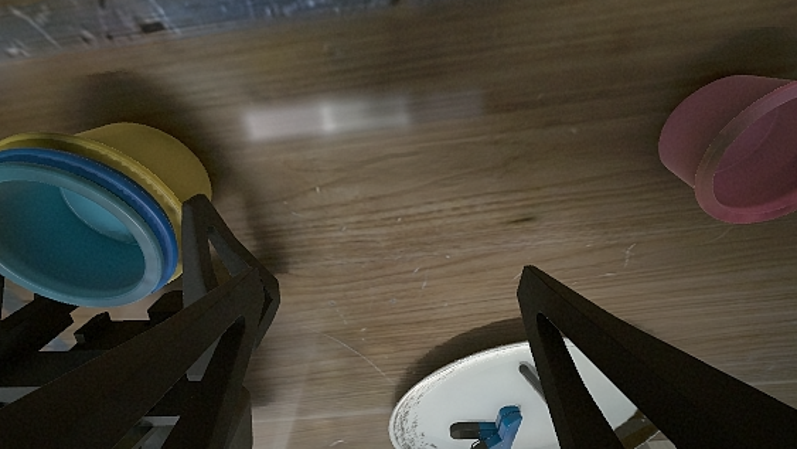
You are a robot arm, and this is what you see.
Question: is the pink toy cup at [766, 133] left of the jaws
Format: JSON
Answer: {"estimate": false}

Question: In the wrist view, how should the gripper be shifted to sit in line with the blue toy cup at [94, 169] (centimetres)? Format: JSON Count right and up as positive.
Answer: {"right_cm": -11.2, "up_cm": 2.6}

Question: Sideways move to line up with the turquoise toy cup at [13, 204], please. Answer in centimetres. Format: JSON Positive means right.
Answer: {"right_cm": -16.4}

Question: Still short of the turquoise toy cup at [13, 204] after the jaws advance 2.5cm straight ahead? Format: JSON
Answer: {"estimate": true}

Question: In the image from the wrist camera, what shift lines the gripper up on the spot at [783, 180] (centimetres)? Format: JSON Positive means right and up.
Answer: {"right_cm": 19.4, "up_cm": 0.5}

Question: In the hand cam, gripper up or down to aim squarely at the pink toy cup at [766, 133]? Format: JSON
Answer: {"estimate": "up"}

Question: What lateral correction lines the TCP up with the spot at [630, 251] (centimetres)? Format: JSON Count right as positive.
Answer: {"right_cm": 16.3}

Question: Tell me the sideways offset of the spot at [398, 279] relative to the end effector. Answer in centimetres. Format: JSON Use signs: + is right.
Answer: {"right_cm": 0.5}

